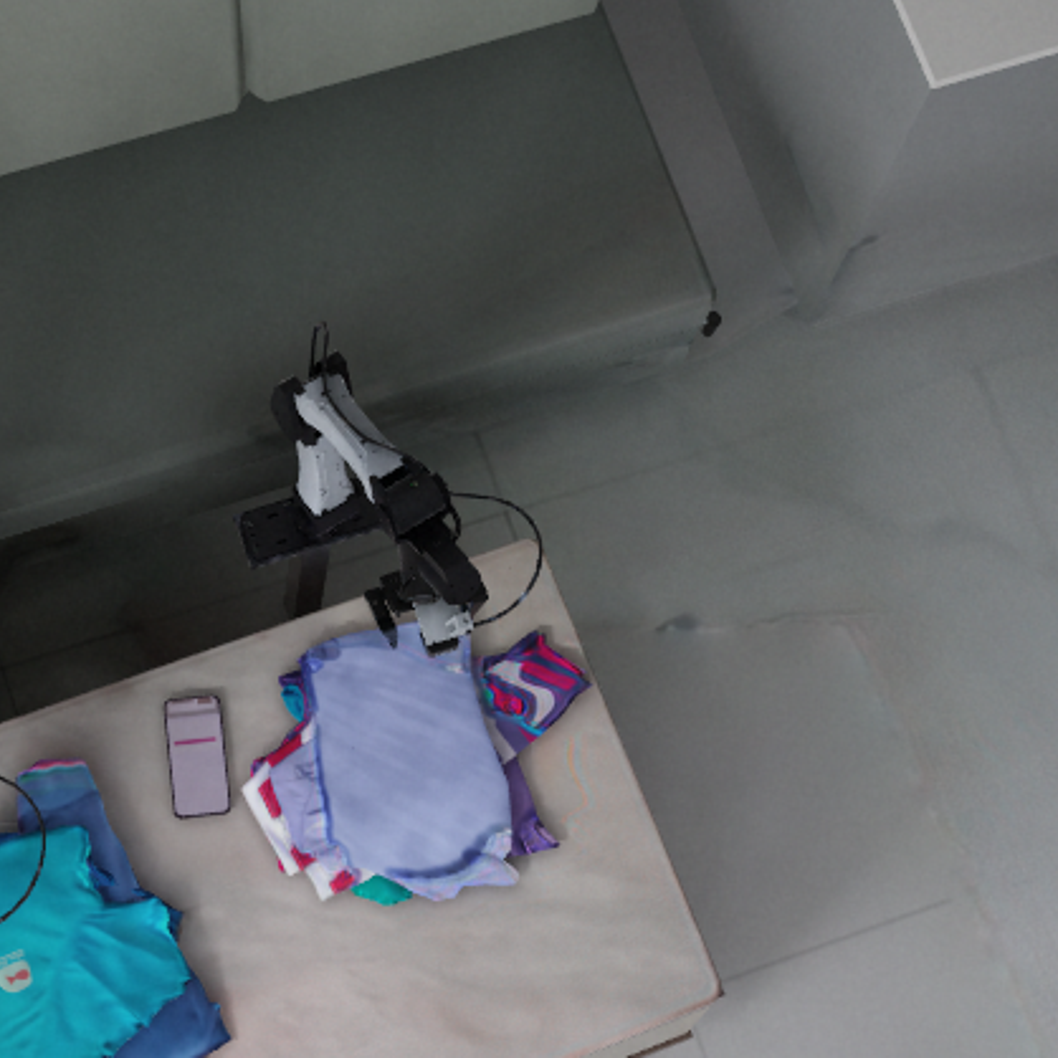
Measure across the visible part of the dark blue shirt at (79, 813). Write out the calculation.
True size ≈ 23.2 cm
Opposite edges: (42, 759), (139, 900)
Size in pixels = sqrt((139 - 42)^2 + (900 - 759)^2) = 171 px
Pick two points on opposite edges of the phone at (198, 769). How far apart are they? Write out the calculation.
True size ≈ 16.8 cm
Opposite edges: (191, 696), (203, 817)
Size in pixels = sqrt((203 - 191)^2 + (817 - 696)^2) = 122 px
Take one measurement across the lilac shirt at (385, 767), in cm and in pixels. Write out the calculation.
True size ≈ 36.8 cm
Opposite edges: (354, 633), (414, 893)
Size in pixels = sqrt((414 - 354)^2 + (893 - 633)^2) = 267 px
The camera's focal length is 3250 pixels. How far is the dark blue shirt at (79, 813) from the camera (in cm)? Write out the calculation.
Depth = focal length * true size / size in pixels = 3250 * 23.2 / 171 = 440.9 cm
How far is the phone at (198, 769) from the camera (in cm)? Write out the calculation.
Depth = focal length * true size / size in pixels = 3250 * 16.8 / 122 = 447.5 cm
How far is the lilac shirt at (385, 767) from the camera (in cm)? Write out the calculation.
Depth = focal length * true size / size in pixels = 3250 * 36.8 / 267 = 447.9 cm
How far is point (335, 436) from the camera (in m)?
4.061
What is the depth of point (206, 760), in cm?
439.5
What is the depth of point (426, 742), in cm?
442.2
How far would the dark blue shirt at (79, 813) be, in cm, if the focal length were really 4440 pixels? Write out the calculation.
Depth = focal length * true size / size in pixels = 4440 * 23.2 / 171 = 602.4 cm
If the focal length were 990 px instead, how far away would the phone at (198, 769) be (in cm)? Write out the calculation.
Depth = focal length * true size / size in pixels = 990 * 16.8 / 122 = 136.3 cm
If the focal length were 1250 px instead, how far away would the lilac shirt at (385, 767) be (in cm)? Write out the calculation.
Depth = focal length * true size / size in pixels = 1250 * 36.8 / 267 = 172.3 cm
